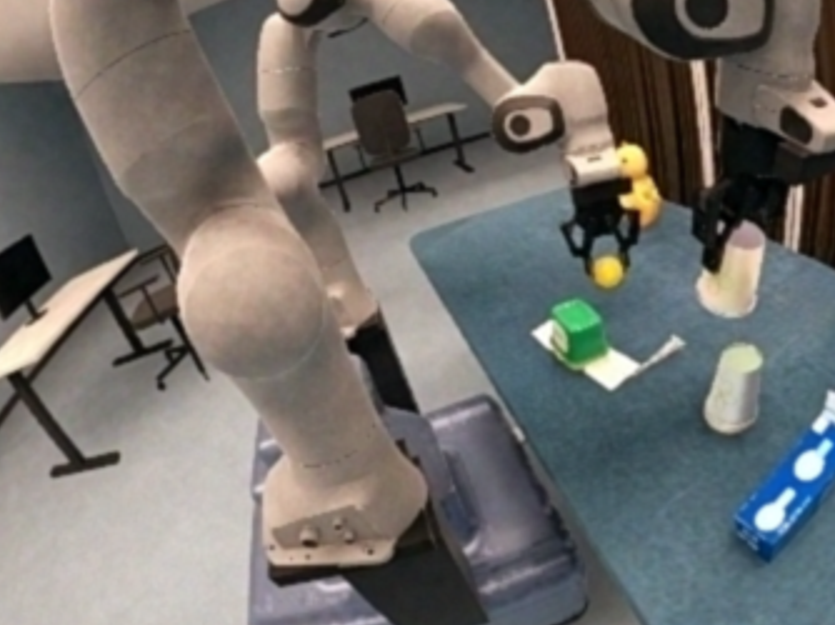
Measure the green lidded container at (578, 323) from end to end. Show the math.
Physical span ≈ 9.8 cm
Opposite edges: (566, 302), (586, 362)
Apparent span = √((586 − 566)² + (362 − 302)²) = 63 px
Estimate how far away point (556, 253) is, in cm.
100.2
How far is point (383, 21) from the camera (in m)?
0.600
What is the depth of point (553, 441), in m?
0.545
